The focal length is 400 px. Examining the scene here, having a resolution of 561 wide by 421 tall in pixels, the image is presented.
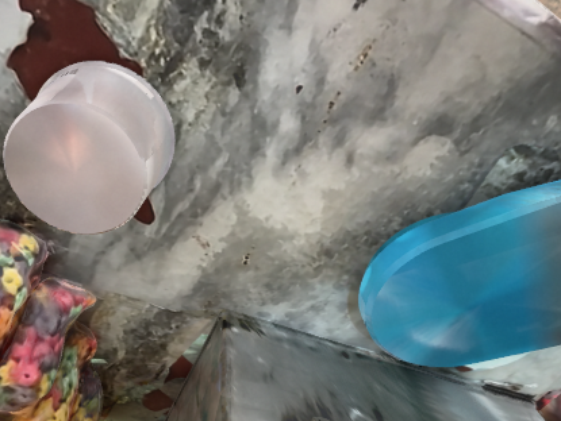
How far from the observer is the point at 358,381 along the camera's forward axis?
38.3 cm

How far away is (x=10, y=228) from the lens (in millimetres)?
289

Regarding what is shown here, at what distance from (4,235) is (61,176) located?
0.115 metres

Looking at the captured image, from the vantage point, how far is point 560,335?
1.254 feet

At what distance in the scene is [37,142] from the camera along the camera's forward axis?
21.0 cm

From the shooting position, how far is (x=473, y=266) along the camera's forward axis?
13.26 inches

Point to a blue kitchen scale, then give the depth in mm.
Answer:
(517,263), 340 mm

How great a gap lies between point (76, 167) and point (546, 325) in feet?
1.246

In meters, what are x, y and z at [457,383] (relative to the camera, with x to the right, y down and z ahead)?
(0.168, 0.179, 0.453)

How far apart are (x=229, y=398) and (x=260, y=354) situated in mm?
61

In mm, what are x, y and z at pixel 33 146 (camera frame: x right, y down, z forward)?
(-147, -38, 211)

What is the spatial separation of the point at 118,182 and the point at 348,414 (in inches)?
10.30

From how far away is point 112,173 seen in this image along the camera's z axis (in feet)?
0.743

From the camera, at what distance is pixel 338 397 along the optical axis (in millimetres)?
352

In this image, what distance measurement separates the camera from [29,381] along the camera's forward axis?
258 millimetres

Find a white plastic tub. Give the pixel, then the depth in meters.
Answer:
(80, 158), 0.219 meters
